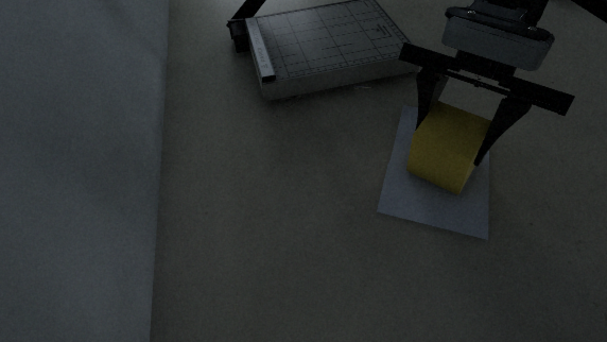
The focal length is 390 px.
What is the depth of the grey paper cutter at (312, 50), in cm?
55.9
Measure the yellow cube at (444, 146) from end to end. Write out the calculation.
Real size ≈ 8.2 cm
Edge pixels: (431, 182), (459, 109)
Apparent size = √((459 - 431)² + (182 - 109)²) = 78 px
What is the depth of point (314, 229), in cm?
38.4
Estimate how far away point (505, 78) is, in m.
0.35
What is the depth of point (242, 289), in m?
0.34
